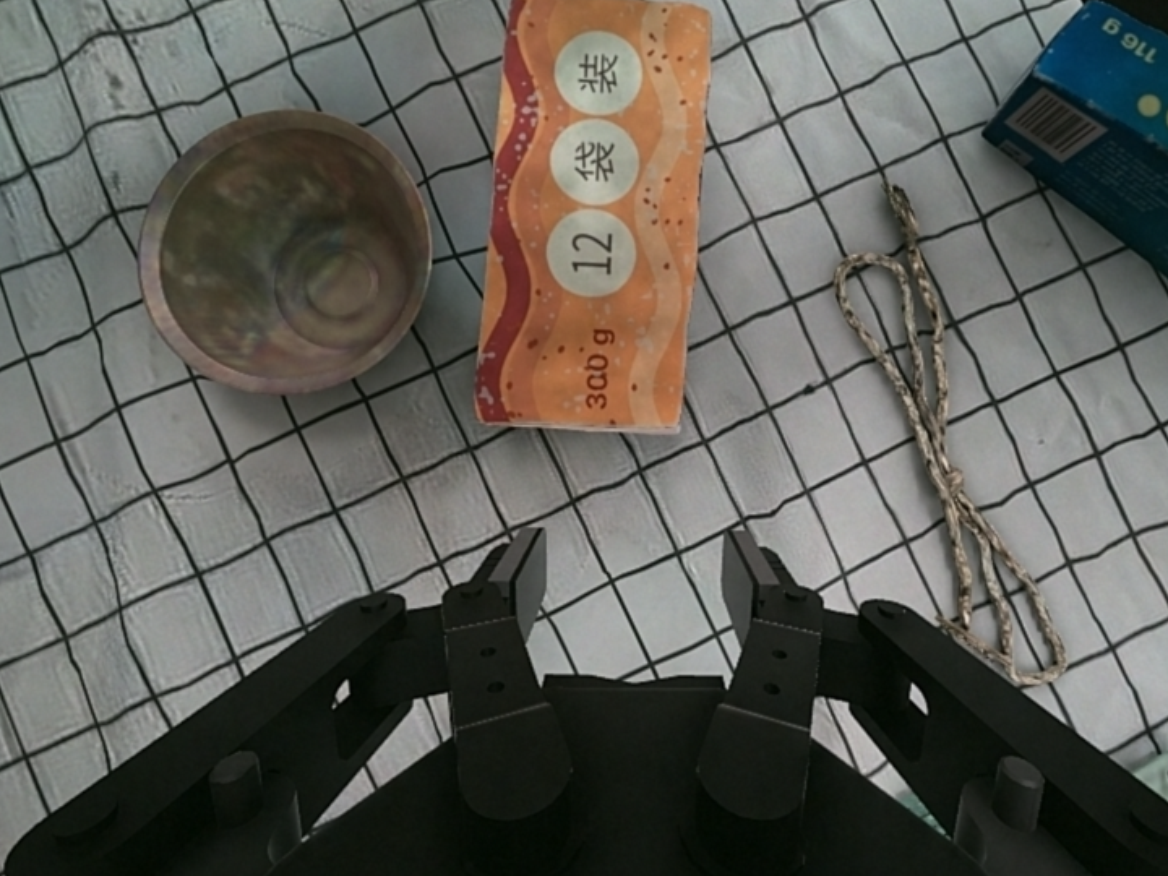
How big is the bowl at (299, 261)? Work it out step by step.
Physical span ≈ 13.1 cm
Edge pixels: (138, 252), (431, 252)
Apparent span = 431 - 138 = 293 px
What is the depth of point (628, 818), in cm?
6.1
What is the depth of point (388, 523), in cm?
26.7
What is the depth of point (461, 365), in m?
0.271
